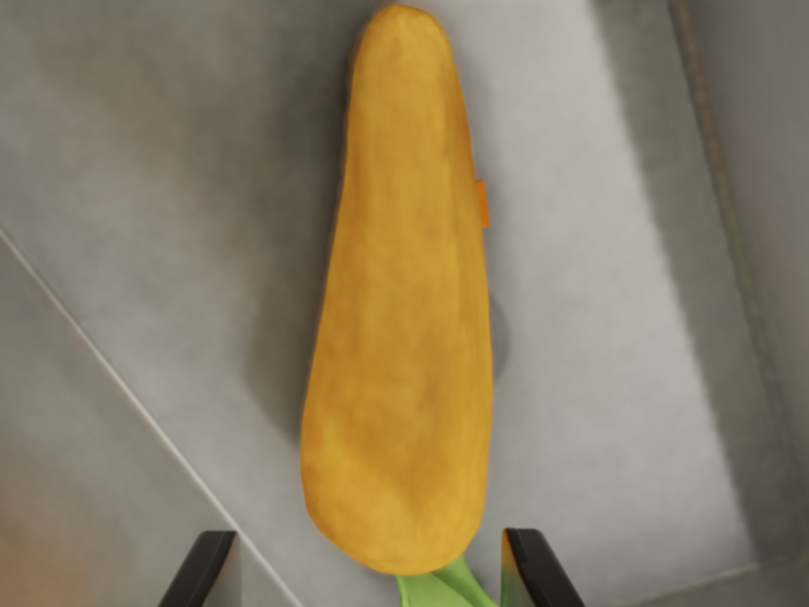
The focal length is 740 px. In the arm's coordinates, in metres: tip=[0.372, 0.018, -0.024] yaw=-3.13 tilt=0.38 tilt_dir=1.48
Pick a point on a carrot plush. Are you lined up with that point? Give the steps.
Carrot plush: at (432, 422)
Spot straight below the gripper: (373, 511)
Error right in the image ~ 0.011 m
Error up in the image ~ 0.016 m
Image right, in the arm's axes = (cos(yaw), sin(yaw)) = (cos(-3.13), sin(-3.13)) = (-1.000, -0.012)
Image up, in the arm's axes = (-sin(yaw), cos(yaw)) = (0.012, -1.000)
Move = error right * image right + error up * image up = 0.011 * (-1.000, -0.012) + 0.016 * (0.012, -1.000) = (-0.011, -0.016) m
New position = tip + move = (0.372, 0.018) + (-0.011, -0.016) = (0.361, 0.002) m
Length of the move = sqrt((-0.011)**2 + (-0.016)**2) = 0.019 m
Lined up (within 0.02 m)? 0.019 < 0.02, so yes
